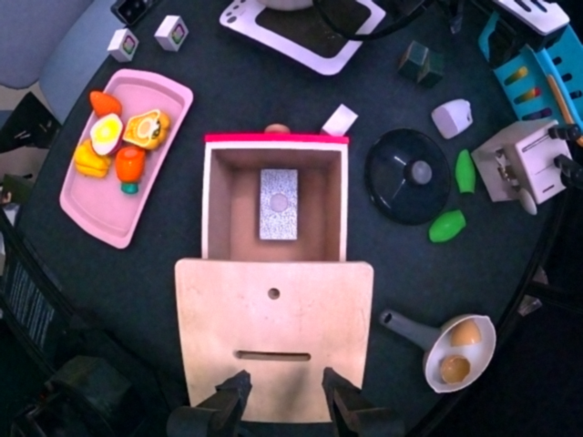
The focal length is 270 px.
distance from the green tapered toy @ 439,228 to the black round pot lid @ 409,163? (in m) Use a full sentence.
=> Measured point to point, the green tapered toy @ 439,228 and the black round pot lid @ 409,163 are 0.087 m apart.
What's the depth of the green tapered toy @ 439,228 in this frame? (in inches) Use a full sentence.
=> Along the camera's viewing axis, the green tapered toy @ 439,228 is 11.4 in out.
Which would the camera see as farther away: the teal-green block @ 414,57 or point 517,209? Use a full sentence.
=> Of the teal-green block @ 414,57 and point 517,209, the more remote from the camera is point 517,209.
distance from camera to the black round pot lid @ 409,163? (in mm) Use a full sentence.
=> Measured from the camera, the black round pot lid @ 409,163 is 280 mm away.
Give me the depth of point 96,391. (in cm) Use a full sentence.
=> From where the picture was taken, point 96,391 is about 19.8 cm away.
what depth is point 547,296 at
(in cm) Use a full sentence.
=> The estimated depth of point 547,296 from the camera is 23.4 cm.
